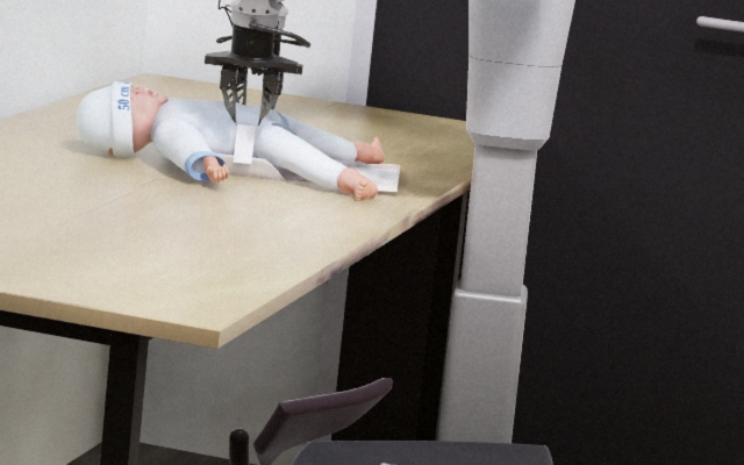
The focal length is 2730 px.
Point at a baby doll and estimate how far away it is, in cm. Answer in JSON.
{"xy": [127, 119], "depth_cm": 448.7}
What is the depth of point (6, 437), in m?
5.060
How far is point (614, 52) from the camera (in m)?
5.155
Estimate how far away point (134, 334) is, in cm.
357.0
